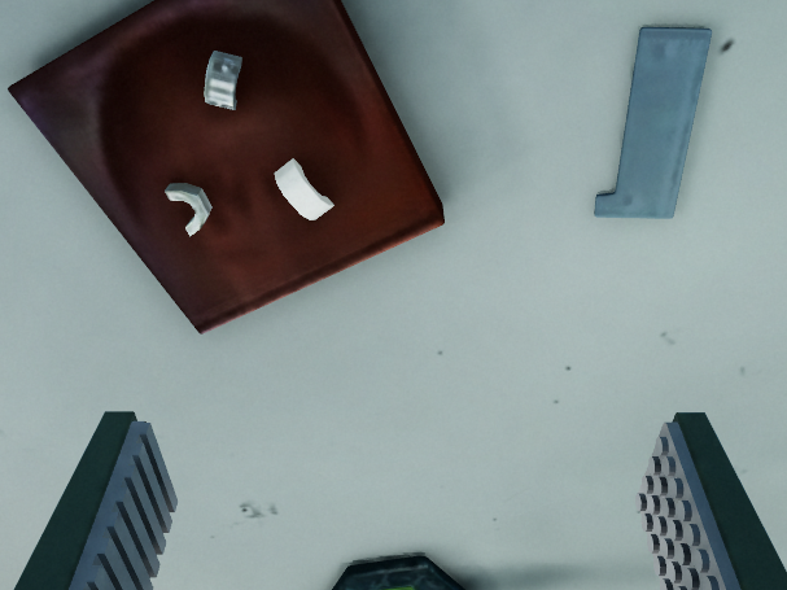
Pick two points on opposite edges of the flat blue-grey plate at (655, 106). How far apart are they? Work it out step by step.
Real size ≈ 6.4 cm
Edge pixels: (632, 217), (672, 27)
Size in pixels = √((672 − 632)² + (217 − 27)²) = 194 px
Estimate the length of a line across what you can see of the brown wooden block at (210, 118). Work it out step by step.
Real size ≈ 10.1 cm
Edge pixels: (152, 1), (297, 290)
Size in pixels = √((297 − 152)² + (290 − 1)²) = 323 px
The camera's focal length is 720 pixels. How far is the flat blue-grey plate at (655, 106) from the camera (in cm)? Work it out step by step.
Depth = focal length × real size / size in pixels = 720 × 6.4 / 194 = 23.8 cm
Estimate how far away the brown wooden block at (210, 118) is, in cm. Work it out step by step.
Depth = focal length × real size / size in pixels = 720 × 10.1 / 323 = 22.5 cm
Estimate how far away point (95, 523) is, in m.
0.10
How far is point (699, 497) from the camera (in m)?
0.10
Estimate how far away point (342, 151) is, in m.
0.23
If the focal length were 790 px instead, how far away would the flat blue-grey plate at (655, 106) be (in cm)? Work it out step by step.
Depth = focal length × real size / size in pixels = 790 × 6.4 / 194 = 26.1 cm
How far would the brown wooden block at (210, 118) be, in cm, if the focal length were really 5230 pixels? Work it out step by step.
Depth = focal length × real size / size in pixels = 5230 × 10.1 / 323 = 163.5 cm
